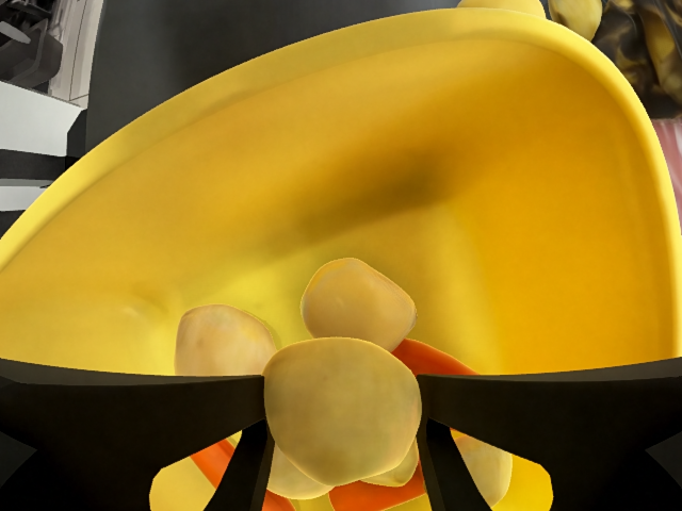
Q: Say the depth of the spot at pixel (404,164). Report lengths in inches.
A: 5 inches
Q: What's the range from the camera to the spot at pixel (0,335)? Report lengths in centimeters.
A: 7 centimeters
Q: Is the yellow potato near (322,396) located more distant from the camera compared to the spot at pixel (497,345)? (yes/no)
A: no
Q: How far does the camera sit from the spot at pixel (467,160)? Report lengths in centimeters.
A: 11 centimeters
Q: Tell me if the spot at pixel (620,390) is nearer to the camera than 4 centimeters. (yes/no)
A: yes
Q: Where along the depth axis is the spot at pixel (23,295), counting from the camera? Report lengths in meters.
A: 0.07 meters
